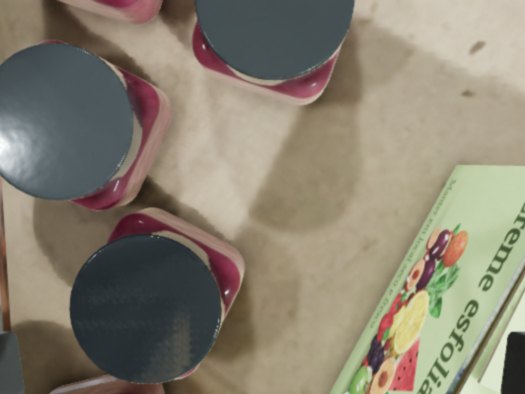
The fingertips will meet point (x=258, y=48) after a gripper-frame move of 0 centimetres to the left, 6 centimetres up and 20 centimetres forward.
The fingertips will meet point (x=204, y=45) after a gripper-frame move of 4 centimetres to the left, 7 centimetres up and 22 centimetres forward.
